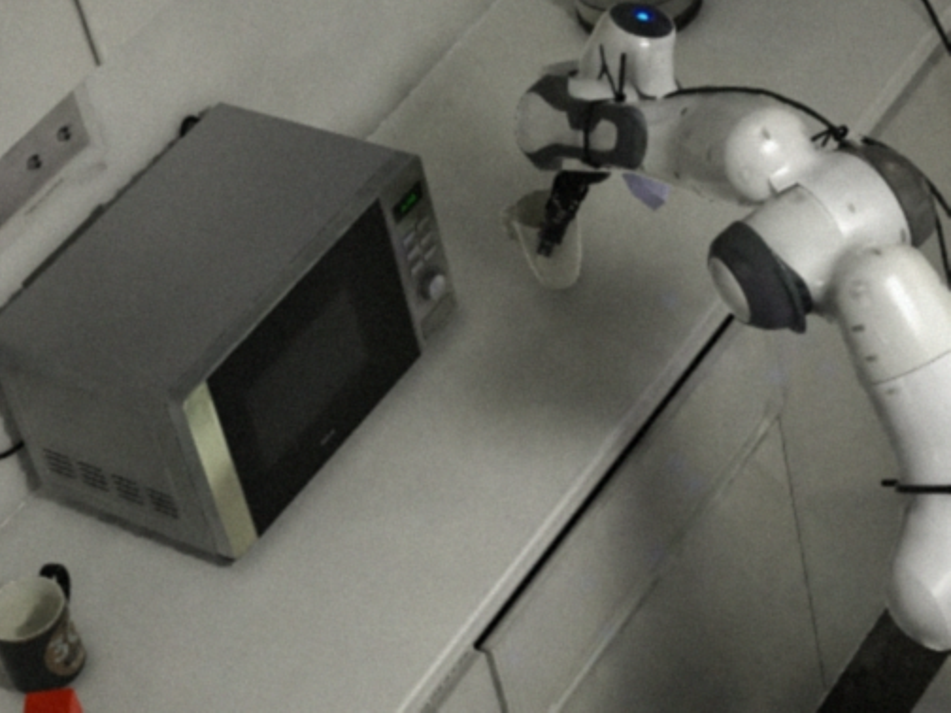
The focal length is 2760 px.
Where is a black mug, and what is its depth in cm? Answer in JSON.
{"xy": [34, 647], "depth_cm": 285.7}
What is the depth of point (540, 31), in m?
3.62
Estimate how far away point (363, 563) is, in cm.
295.0
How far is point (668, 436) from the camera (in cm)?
310.8
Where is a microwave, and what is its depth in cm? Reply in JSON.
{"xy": [117, 398], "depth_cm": 288.8}
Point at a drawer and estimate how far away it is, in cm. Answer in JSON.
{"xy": [587, 570], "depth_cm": 302.7}
